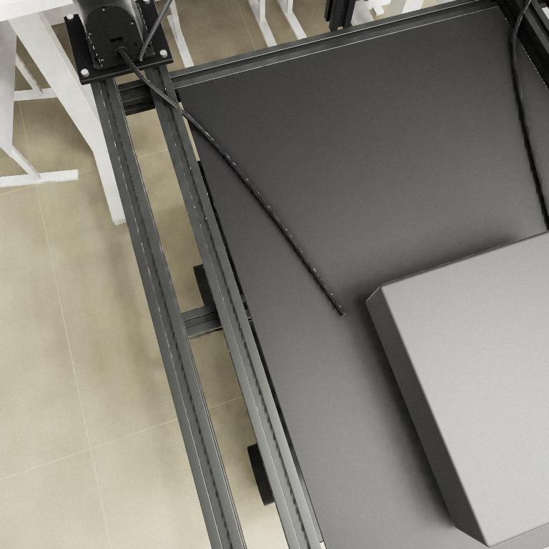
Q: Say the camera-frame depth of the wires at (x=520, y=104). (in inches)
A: The wires at (x=520, y=104) sit 24.6 inches from the camera.
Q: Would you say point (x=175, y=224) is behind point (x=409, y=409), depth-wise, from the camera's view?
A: Yes
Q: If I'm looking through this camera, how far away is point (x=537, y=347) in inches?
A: The distance from the camera to point (x=537, y=347) is 18.2 inches.
